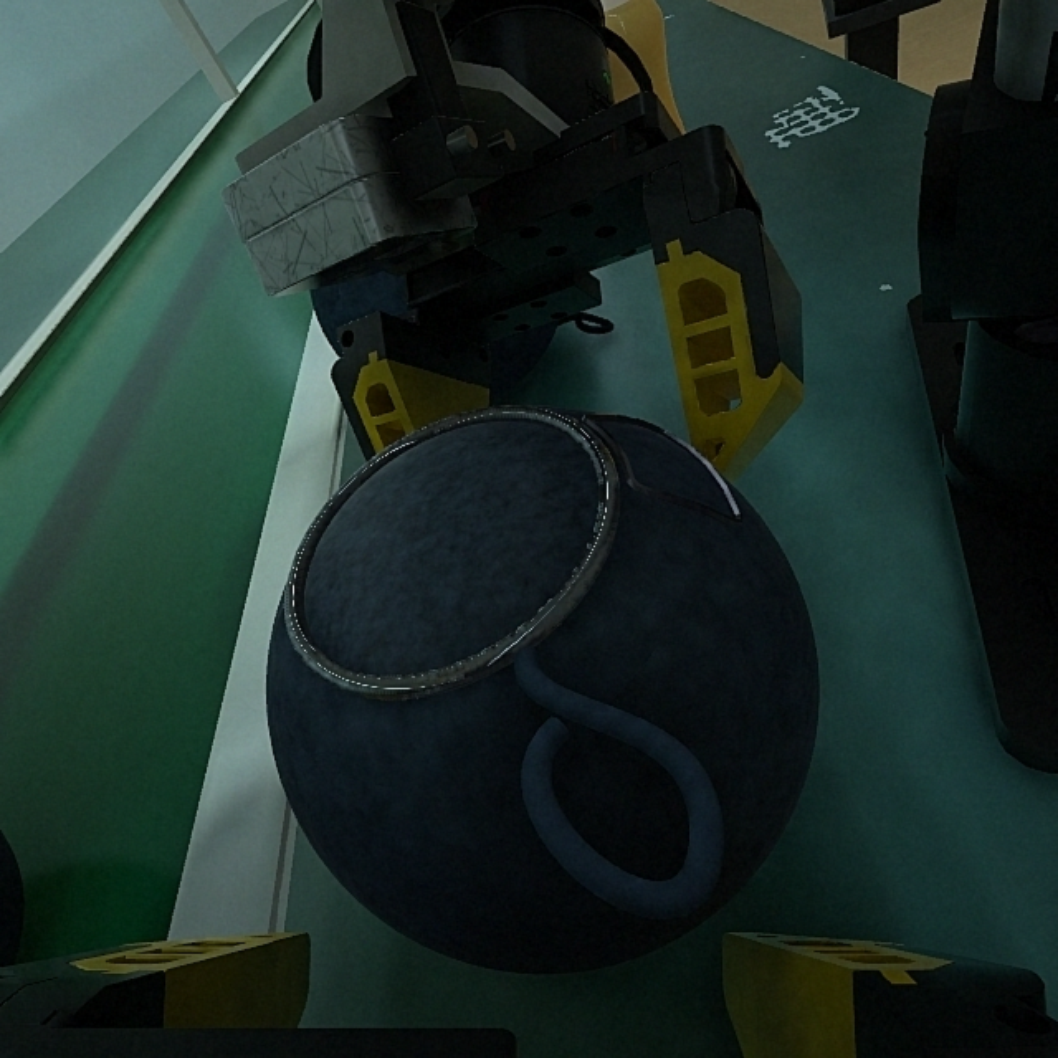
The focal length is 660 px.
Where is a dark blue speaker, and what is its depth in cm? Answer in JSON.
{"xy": [498, 731], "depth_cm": 10.5}
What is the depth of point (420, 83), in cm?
13.0
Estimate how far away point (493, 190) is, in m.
0.19
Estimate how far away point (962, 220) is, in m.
0.12
